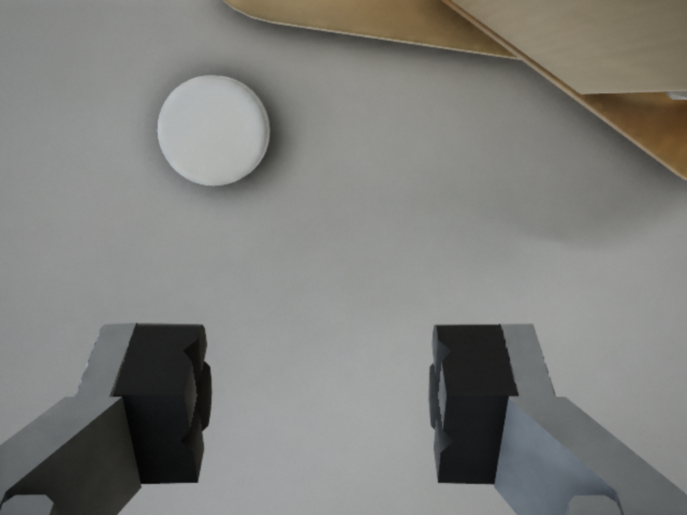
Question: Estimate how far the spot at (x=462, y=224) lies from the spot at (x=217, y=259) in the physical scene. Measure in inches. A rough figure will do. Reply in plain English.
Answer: A string stretched from the spot at (x=217, y=259) to the spot at (x=462, y=224) would measure 3 in.

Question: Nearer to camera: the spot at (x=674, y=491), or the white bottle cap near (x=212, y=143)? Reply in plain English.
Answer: Between the spot at (x=674, y=491) and the white bottle cap near (x=212, y=143), the one more in the foreground is the spot at (x=674, y=491).

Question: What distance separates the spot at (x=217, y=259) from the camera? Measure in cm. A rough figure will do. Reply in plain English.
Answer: The spot at (x=217, y=259) appears at a camera distance of 23 cm.

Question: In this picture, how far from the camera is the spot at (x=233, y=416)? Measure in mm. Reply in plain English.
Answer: The range from the camera to the spot at (x=233, y=416) is 240 mm.

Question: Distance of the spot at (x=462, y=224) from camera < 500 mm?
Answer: Yes

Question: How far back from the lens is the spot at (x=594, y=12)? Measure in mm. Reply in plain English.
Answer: Along the camera's viewing axis, the spot at (x=594, y=12) is 130 mm out.

